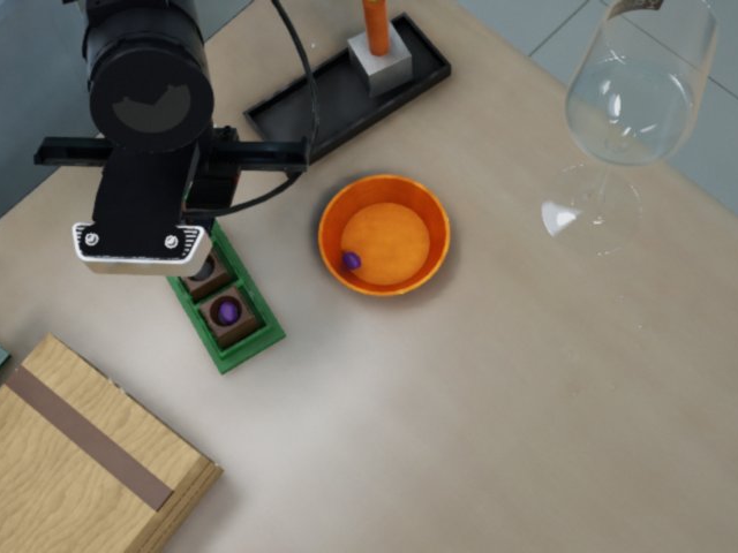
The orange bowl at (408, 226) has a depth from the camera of 67.1 cm.
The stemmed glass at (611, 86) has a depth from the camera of 47.4 cm.
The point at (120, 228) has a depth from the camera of 49.9 cm.
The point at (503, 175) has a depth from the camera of 68.5 cm.
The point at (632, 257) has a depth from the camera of 65.5 cm.
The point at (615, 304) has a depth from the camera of 64.3 cm.
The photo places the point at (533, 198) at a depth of 67.7 cm.
